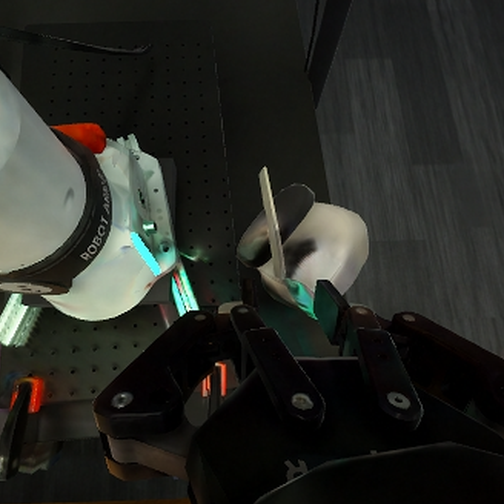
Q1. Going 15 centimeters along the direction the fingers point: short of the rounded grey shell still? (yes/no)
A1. No

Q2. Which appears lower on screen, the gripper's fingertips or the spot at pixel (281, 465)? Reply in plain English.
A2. The spot at pixel (281, 465) is lower in the image.

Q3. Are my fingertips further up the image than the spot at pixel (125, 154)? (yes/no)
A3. No.

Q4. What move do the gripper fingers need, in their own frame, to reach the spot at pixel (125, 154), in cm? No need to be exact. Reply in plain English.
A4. About 14 centimeters to the left, 8 centimeters up and 19 centimeters forward.

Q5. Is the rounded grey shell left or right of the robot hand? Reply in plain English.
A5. Right, judging by the image.

